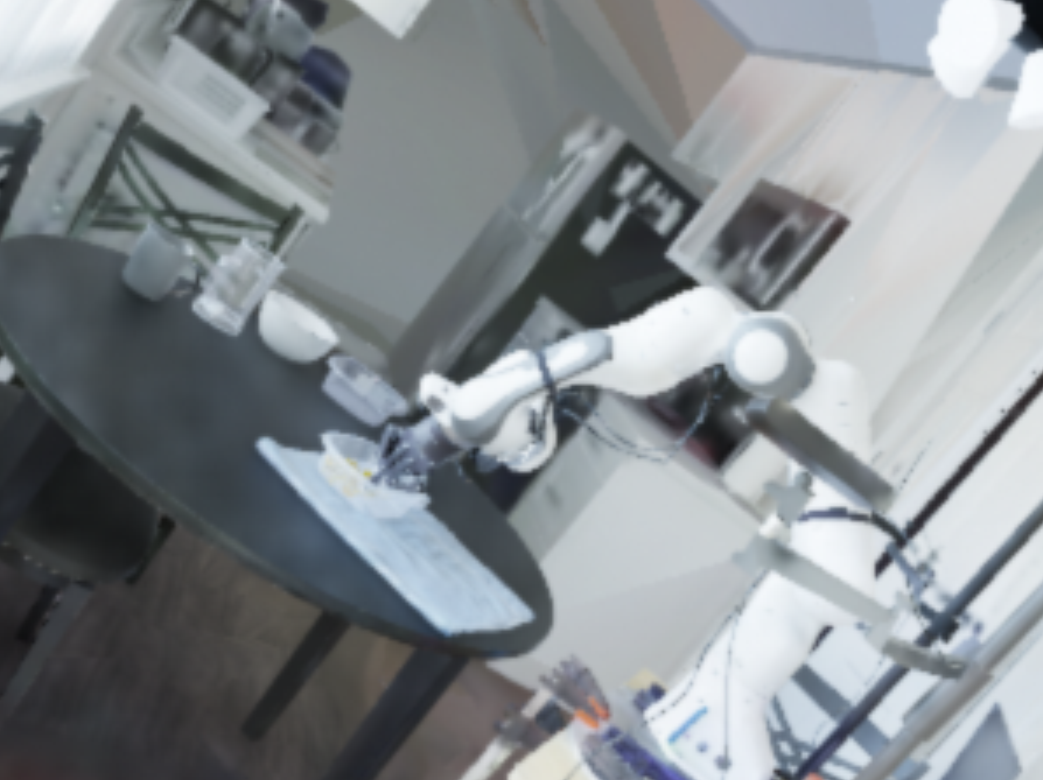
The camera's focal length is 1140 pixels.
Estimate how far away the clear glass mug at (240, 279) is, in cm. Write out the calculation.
Physical size ≈ 17.5 cm
Opposite edges: (210, 322), (262, 248)
Size in pixels = √((262 - 210)² + (322 - 248)²) = 90 px
Distance = focal length × physical size / size in pixels = 1140 × 17.5 / 90 = 221.7 cm
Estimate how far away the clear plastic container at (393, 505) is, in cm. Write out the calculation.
Physical size ≈ 17.5 cm
Opposite edges: (322, 434), (402, 513)
Size in pixels = √((402 - 322)² + (513 - 434)²) = 112 px
Distance = focal length × physical size / size in pixels = 1140 × 17.5 / 112 = 178.1 cm
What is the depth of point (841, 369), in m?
1.544
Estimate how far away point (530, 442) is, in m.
1.654
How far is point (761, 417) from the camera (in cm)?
103.2
